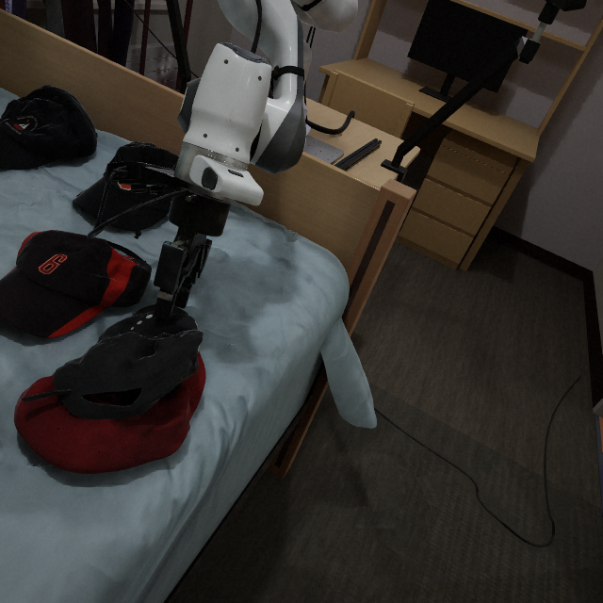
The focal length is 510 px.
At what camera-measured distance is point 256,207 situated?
1.195 meters

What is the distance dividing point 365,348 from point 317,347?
122.0 centimetres

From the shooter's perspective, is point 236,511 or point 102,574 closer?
point 102,574

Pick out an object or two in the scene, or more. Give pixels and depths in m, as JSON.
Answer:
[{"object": "dark grey cap", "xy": [119, 354], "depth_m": 0.588}]

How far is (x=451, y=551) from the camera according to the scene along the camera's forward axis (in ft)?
5.093

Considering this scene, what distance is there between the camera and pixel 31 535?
0.506m

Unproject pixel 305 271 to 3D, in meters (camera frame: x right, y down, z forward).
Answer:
(0.009, -0.060, 1.024)

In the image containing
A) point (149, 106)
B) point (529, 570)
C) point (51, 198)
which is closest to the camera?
point (51, 198)

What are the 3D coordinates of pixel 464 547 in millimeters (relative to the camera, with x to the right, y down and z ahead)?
(505, 761, 1576)

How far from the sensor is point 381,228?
106.4 cm

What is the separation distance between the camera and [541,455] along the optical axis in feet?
6.558

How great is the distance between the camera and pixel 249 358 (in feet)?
2.644

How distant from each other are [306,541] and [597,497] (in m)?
1.192

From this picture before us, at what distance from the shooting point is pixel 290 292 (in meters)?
0.968

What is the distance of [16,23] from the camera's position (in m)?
1.252

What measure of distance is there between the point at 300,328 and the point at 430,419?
123.5cm

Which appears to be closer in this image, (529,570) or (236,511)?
(236,511)

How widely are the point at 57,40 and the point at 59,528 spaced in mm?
1156
